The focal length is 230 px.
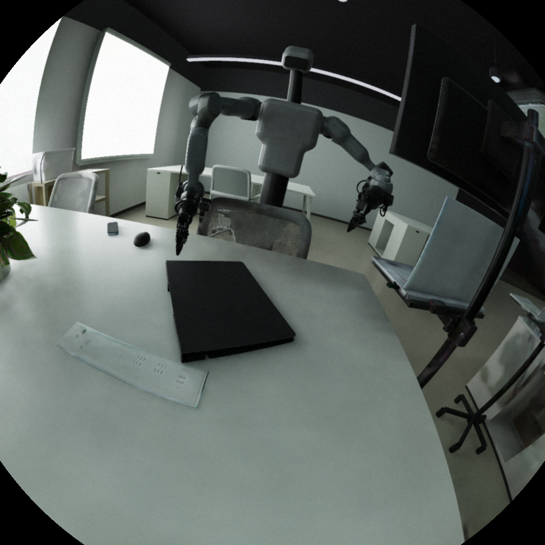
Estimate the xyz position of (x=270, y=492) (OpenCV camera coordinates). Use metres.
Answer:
(-0.003, 0.280, 0.196)

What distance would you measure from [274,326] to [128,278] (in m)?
0.40

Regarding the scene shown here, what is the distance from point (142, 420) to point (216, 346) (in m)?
0.18

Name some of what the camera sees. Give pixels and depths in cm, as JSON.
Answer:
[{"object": "green plant", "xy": [20, 251], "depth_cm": 35.9}, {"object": "black rectangular slab", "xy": [208, 310], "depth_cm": 45.3}]

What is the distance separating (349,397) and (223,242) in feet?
2.19

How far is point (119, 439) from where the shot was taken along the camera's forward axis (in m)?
0.20

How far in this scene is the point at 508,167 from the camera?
0.32 meters

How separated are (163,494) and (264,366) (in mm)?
278

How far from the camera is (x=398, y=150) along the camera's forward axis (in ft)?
1.23

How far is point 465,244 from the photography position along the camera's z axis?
0.41m

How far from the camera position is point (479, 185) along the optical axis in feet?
1.21

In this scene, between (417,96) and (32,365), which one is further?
(417,96)

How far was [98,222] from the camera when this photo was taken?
0.77 meters

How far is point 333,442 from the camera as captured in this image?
0.901 feet

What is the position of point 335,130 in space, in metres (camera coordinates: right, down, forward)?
(0.304, -0.687, 0.925)

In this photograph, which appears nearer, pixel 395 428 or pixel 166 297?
pixel 395 428

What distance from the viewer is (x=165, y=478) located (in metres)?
0.18
